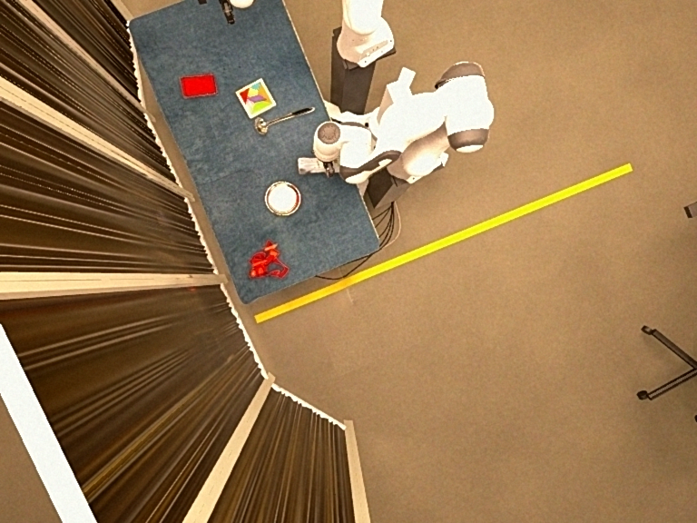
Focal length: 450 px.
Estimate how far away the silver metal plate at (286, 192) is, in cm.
177.4
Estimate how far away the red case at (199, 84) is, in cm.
176.1
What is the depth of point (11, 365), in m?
0.723
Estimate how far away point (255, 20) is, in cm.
180.4
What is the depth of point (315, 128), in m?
1.807
